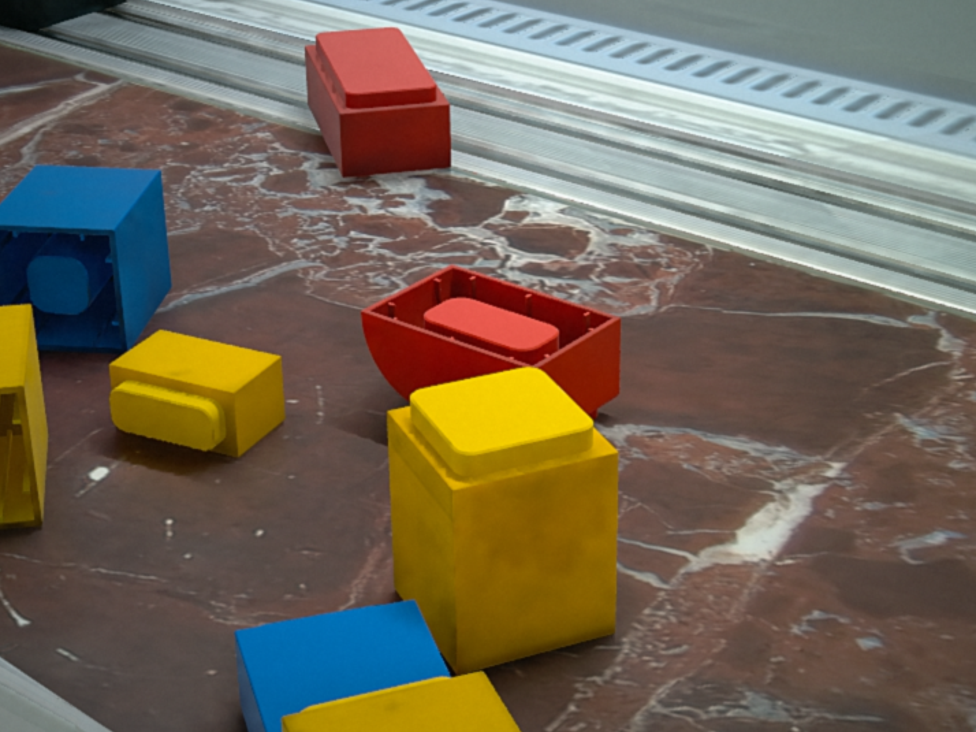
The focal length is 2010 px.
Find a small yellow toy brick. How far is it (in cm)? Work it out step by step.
Pixel: (174, 408)
Endpoints: (109, 374), (284, 412)
Apparent span = √((284 - 109)² + (412 - 374)²) = 179 px
Actual span ≈ 3.8 cm
Depth = focal length × actual span / apparent span = 2010 × 3.8 / 179 = 42.7 cm
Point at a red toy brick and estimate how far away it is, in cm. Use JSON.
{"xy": [346, 70], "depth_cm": 58.1}
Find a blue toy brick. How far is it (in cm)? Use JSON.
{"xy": [88, 292], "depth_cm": 46.9}
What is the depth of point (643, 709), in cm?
35.2
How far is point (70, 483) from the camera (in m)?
0.420
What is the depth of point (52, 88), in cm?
64.2
